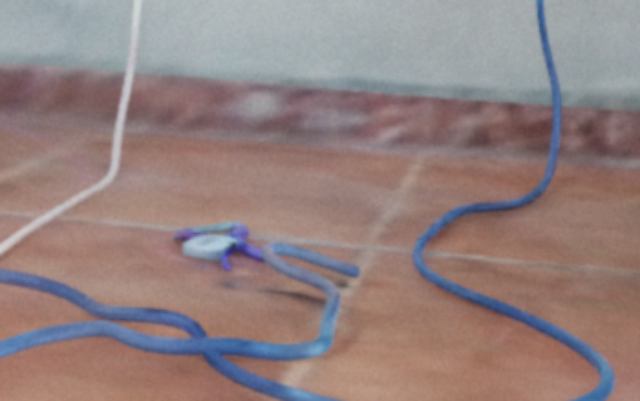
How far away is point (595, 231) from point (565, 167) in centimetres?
39.2

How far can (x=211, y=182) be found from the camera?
163.0 cm

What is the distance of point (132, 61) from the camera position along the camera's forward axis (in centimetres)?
185.4

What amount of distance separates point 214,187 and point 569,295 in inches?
24.43

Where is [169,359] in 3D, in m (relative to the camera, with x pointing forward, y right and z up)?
(0.969, -0.140, -0.148)

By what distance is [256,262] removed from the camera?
125.3 cm

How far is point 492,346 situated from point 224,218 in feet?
1.70

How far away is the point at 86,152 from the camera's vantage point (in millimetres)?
1805

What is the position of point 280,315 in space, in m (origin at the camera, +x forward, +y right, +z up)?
(1.087, -0.041, -0.120)

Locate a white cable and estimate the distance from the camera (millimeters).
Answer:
(127,90), 1823 millimeters

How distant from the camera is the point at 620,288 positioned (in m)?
1.21

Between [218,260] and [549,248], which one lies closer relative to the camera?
[218,260]

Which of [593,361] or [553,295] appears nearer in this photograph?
[593,361]

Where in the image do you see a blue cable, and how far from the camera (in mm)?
(216, 352), 955 mm

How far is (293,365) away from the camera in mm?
967

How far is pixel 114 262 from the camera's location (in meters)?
1.24

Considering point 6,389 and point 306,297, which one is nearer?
point 6,389

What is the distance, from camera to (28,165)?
5.577ft

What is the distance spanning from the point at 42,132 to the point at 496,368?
4.056ft
